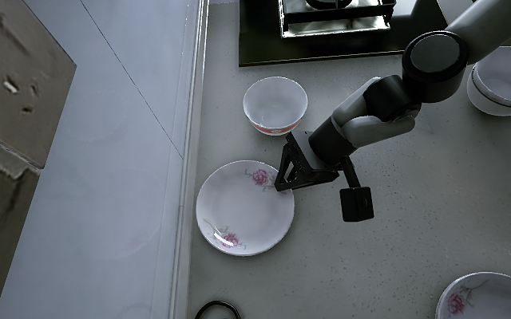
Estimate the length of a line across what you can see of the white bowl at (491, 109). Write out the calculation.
True size ~ 7.9 cm
Opposite edges: (468, 77), (500, 115)
Apparent size = sqrt((500 - 468)**2 + (115 - 77)**2) = 50 px
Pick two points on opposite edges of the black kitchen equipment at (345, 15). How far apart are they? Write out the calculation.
True size ~ 21.3 cm
Opposite edges: (284, 15), (392, 15)
Apparent size = 392 - 284 = 108 px
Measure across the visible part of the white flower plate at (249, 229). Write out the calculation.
True size ~ 15.2 cm
Opposite edges: (216, 170), (272, 247)
Apparent size = sqrt((272 - 216)**2 + (247 - 170)**2) = 95 px
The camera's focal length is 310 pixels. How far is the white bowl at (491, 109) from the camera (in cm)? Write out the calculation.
Distance from the camera = focal length * true size / apparent size = 310 * 7.9 / 50 = 49.0 cm
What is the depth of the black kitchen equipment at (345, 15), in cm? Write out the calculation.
Distance from the camera = focal length * true size / apparent size = 310 * 21.3 / 108 = 61.1 cm
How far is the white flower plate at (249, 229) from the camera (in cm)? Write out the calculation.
Distance from the camera = focal length * true size / apparent size = 310 * 15.2 / 95 = 49.6 cm
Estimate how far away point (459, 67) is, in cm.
31.8
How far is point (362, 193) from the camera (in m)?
0.38
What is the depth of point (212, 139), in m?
0.56
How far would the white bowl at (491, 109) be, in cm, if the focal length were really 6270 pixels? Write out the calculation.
Distance from the camera = focal length * true size / apparent size = 6270 * 7.9 / 50 = 990.7 cm
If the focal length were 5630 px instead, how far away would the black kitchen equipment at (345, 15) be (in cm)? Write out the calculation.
Distance from the camera = focal length * true size / apparent size = 5630 * 21.3 / 108 = 1110.4 cm
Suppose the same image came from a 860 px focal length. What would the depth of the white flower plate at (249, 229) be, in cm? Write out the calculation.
Distance from the camera = focal length * true size / apparent size = 860 * 15.2 / 95 = 137.6 cm
